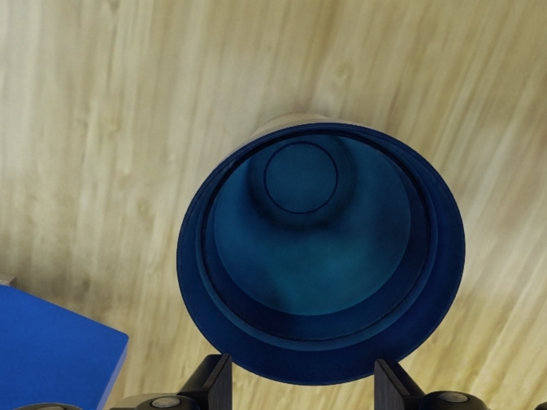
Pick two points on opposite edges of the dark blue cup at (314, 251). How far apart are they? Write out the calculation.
Physical span ≈ 8.6 cm
Endpoints: (196, 192), (445, 316)
Span in pixels = √((445 − 196)² + (316 − 192)²) = 278 px
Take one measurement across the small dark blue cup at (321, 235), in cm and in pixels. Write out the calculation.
Physical span ≈ 7.6 cm
Endpoints: (200, 235), (430, 235)
Span in pixels = 430 − 200 = 230 px
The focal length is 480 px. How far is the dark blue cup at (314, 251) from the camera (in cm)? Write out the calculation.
Depth = focal length × physical span / span in pixels = 480 × 8.6 / 278 = 14.8 cm
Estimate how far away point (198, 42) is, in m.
0.225
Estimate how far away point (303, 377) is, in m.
0.161
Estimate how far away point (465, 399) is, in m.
0.086
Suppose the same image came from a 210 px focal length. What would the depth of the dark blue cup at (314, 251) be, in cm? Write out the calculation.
Depth = focal length × physical span / span in pixels = 210 × 8.6 / 278 = 6.5 cm
